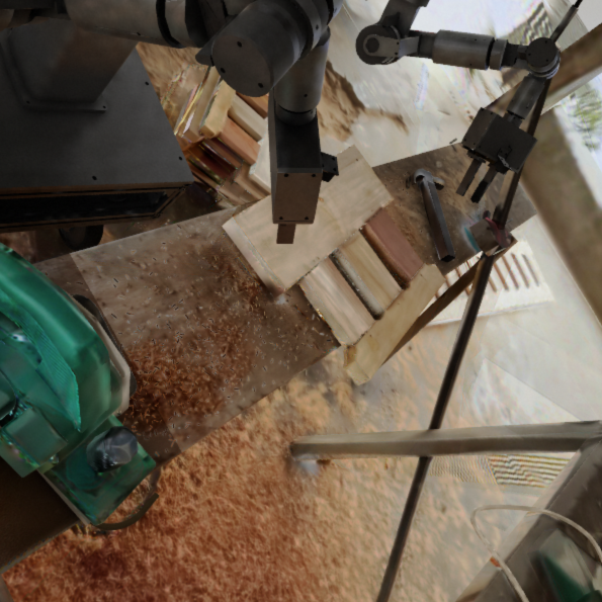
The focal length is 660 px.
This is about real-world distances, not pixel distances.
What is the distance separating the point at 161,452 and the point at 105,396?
6.25 inches

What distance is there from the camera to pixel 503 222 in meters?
1.637

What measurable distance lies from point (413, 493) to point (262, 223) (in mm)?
1041

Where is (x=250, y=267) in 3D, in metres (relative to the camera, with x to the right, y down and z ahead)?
(-0.082, -0.054, 1.064)

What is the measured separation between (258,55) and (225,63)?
0.120ft

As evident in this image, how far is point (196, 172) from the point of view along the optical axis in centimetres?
206.0

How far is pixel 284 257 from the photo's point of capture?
108.7 cm

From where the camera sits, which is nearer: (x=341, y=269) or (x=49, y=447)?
(x=49, y=447)

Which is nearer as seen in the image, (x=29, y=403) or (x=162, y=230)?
(x=29, y=403)

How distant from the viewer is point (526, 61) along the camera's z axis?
4.459 feet

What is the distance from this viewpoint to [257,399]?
3.135 feet

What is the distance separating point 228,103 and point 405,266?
999mm

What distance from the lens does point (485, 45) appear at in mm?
1361

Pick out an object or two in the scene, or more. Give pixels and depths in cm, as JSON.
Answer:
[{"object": "wooden slatted panel", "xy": [359, 187], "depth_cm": 134.0}, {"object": "green electric planer", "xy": [36, 378], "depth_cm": 64.8}, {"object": "bar clamp", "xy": [490, 240], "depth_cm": 159.7}]

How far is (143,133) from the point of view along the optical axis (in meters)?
1.424

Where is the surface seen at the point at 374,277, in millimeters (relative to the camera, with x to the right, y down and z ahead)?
(137, -44, 1241)

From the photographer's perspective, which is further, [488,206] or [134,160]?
[488,206]

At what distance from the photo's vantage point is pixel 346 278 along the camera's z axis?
4.023ft
